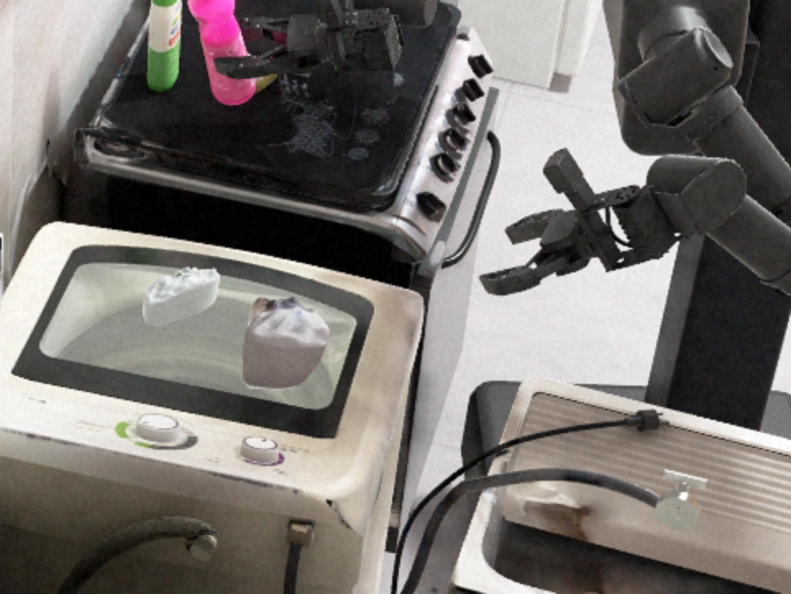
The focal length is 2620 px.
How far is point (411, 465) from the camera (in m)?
4.378
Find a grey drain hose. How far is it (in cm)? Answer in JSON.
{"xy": [182, 525], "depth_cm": 341.6}
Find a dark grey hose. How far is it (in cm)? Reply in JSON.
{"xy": [570, 478], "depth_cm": 335.9}
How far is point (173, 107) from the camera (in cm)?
414.4
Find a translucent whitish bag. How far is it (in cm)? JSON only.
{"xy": [279, 327], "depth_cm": 359.6}
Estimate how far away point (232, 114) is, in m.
4.140
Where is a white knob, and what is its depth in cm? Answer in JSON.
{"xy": [163, 432], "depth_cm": 347.4}
